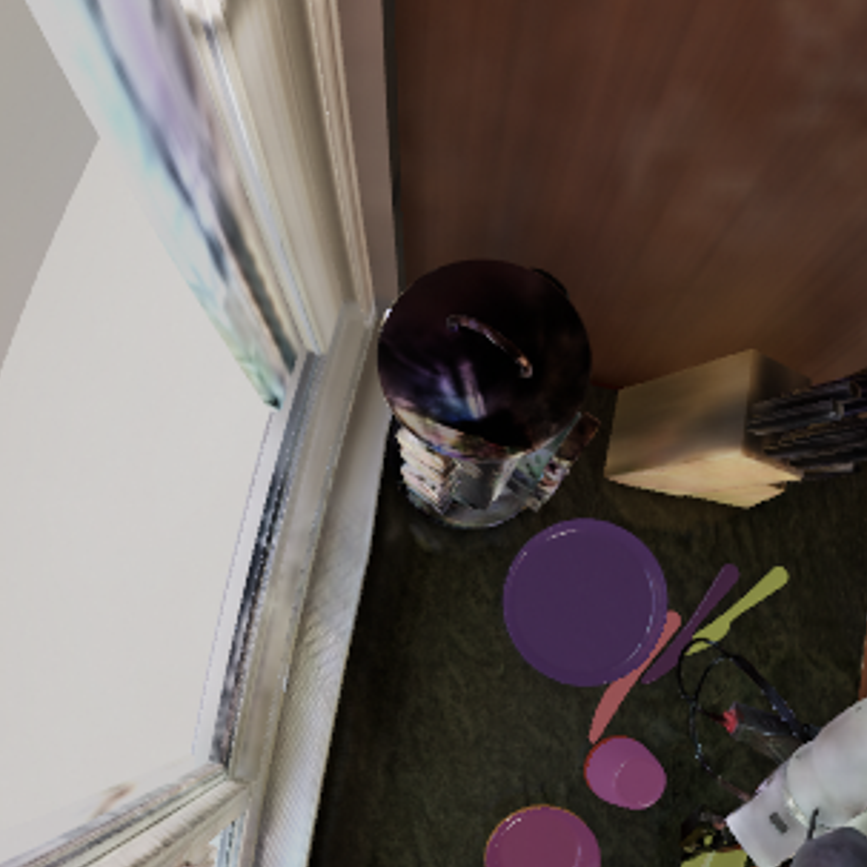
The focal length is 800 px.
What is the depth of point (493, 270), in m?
0.619
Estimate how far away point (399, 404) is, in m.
0.582
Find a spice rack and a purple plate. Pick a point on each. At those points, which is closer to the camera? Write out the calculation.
Spice rack: pixel (490, 347), depth ≈ 59.6 cm
Purple plate: pixel (562, 596), depth ≈ 89.0 cm
Compare the depths: 59.6 < 89.0
Closer: spice rack
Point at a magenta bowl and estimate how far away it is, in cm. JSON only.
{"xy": [539, 862], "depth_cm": 79.5}
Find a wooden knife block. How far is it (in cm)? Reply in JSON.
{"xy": [719, 464], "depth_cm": 77.8}
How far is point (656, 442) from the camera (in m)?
0.849
